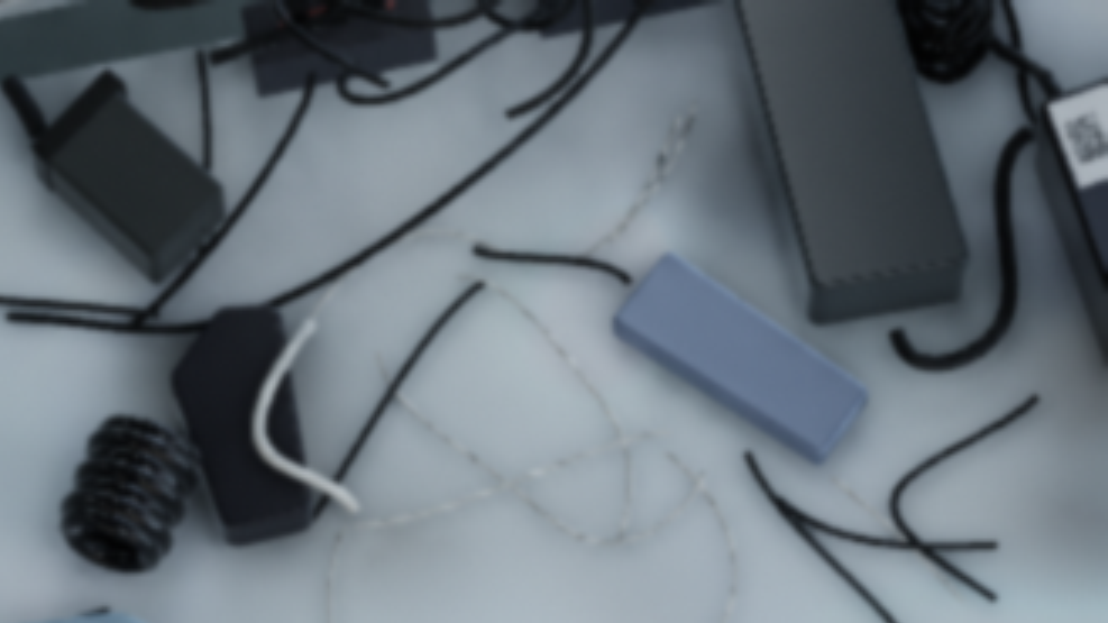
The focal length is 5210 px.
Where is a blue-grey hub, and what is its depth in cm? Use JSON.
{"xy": [813, 388], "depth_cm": 261.0}
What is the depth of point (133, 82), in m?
2.731
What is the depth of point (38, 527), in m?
2.622
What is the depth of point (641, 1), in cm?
265.7
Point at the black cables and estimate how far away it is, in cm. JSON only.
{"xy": [506, 28], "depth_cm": 265.0}
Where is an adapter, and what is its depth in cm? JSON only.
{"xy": [139, 170], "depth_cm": 266.7}
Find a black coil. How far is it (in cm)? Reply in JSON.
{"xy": [133, 476], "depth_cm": 256.4}
